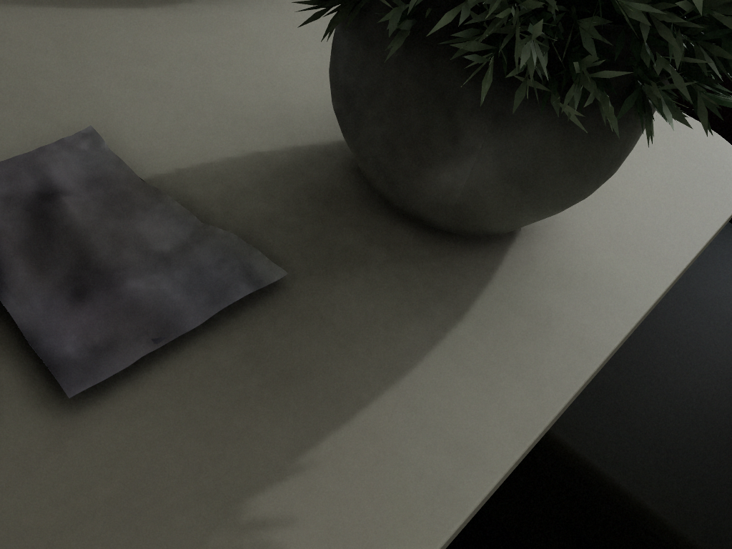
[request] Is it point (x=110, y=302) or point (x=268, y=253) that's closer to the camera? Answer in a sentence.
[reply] In this photo, of point (x=110, y=302) and point (x=268, y=253), the one closer to the camera is point (x=110, y=302).
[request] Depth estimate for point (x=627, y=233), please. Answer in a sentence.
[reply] The distance between the lens and point (x=627, y=233) is 23.9cm.
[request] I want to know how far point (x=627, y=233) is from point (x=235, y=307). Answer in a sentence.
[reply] Point (x=627, y=233) and point (x=235, y=307) sit about 14.2cm from each other.
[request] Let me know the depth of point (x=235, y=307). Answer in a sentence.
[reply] Along the camera's viewing axis, point (x=235, y=307) is 17.0cm out.
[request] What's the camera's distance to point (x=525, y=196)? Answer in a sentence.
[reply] Point (x=525, y=196) lies at roughly 18.4cm from the camera.
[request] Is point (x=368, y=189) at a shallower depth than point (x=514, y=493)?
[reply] yes
